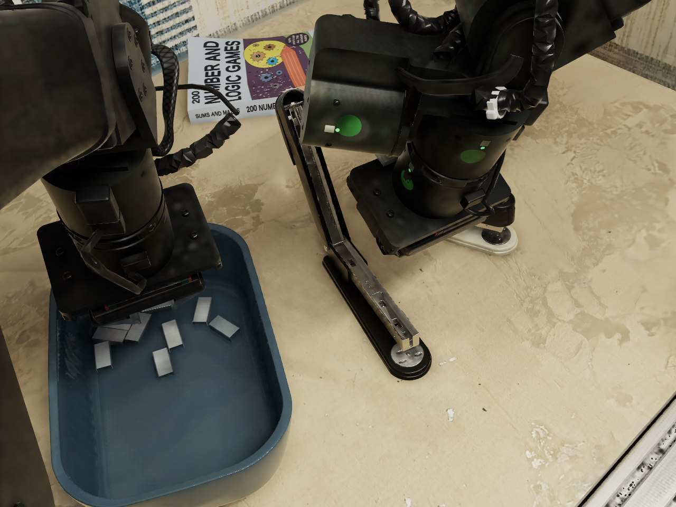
Which is nearer in depth, the point at x=231, y=86 or the silver staples @ x=100, y=351? Answer: It looks like the silver staples @ x=100, y=351 is nearer.
Estimate the camera's range to the point at x=634, y=401. (in mm) Answer: It's about 554 mm away.
Let me know the depth of the black stapler @ x=403, y=365. (in mm) Answer: 577 mm, roughly.
How far is the point at x=248, y=491 from me, looking through this camera? (in mm) Answer: Depth: 497 mm.
does the point at x=128, y=183 sit further than 200 mm away from the lens
Return a boolean. Answer: true
The point at x=213, y=100 vs the point at x=32, y=92, which is nearer the lens? Answer: The point at x=32, y=92 sits closer.
Find the distance between the point at x=141, y=471 and the camera. (in mm) Answer: Depth: 533 mm.
